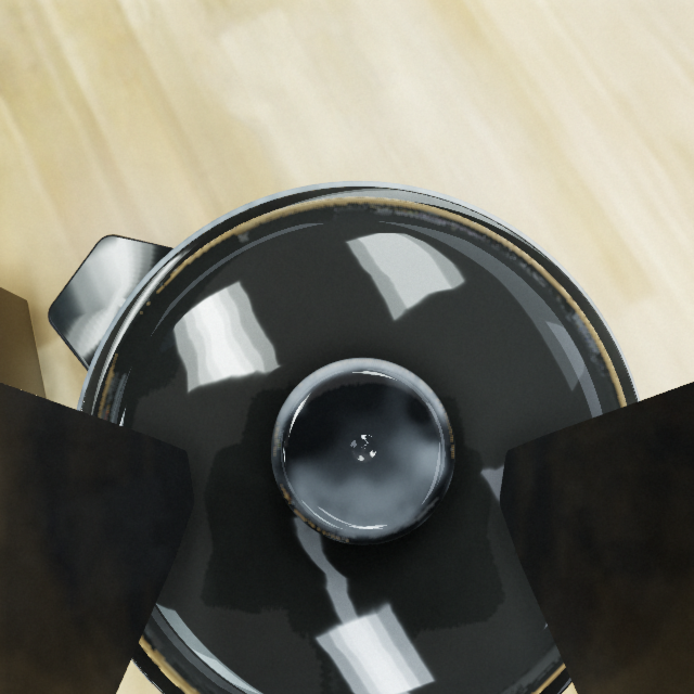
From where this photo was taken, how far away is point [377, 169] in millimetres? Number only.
202
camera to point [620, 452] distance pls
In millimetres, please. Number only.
59
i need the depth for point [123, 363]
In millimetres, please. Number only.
117
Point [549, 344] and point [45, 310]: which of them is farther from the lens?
point [45, 310]
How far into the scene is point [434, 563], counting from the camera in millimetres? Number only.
106
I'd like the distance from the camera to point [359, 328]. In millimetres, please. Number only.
115
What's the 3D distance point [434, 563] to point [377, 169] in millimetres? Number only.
142
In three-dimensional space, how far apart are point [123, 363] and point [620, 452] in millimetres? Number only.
95
